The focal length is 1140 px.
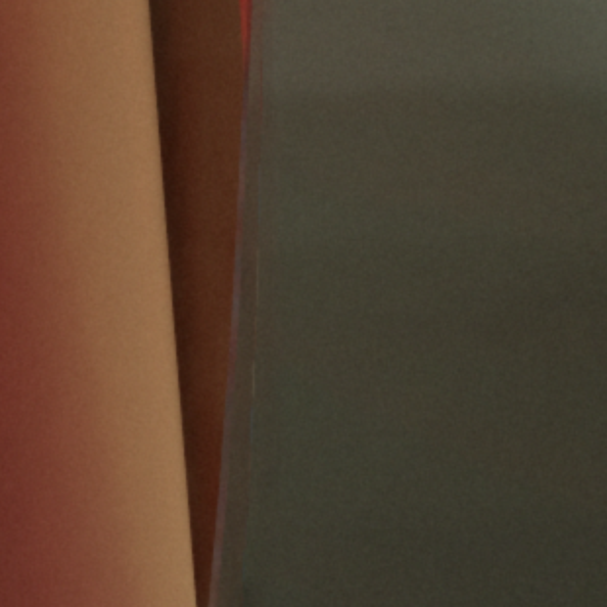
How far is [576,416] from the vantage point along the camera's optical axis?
0.026m

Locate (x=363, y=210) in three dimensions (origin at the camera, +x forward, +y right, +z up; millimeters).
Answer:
(34, 2, 3)

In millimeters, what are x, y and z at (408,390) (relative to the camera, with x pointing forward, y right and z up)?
(27, 2, -2)

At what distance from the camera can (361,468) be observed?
0.081 ft

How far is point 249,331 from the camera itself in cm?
2.9

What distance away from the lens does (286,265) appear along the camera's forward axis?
3.1 cm

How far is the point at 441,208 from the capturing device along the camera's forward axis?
0.034 metres

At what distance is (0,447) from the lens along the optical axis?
0.381 ft

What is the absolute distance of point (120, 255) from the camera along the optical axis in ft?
0.742

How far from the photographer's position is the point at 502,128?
0.038 metres

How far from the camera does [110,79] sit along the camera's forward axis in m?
0.216

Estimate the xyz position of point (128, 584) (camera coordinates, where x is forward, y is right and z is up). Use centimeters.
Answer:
(22.7, -3.6, -5.7)
